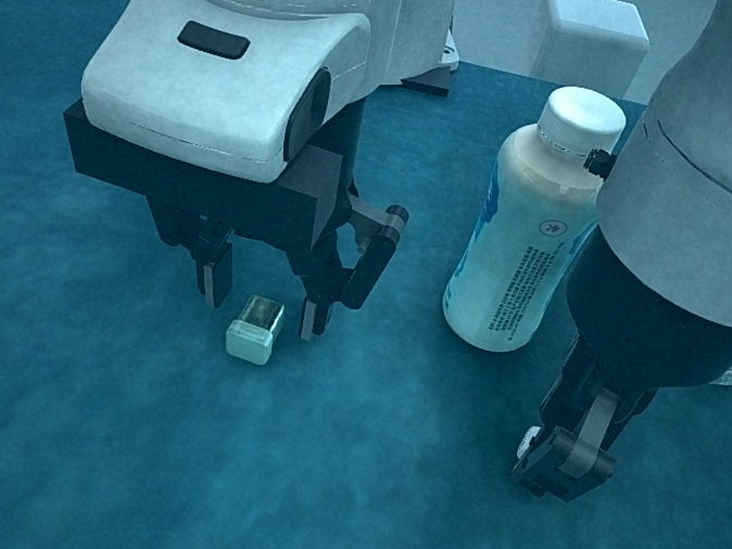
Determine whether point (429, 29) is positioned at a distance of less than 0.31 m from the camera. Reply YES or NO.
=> NO.
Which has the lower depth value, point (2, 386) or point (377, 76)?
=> Point (377, 76), by the look of it.
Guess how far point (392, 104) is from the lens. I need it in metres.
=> Point (392, 104) sits about 0.597 m away.
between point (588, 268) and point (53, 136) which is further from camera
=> I think point (53, 136).
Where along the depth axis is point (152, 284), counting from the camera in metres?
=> Somewhere near 0.409 m.
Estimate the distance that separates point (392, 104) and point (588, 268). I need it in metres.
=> They're about 0.382 m apart.
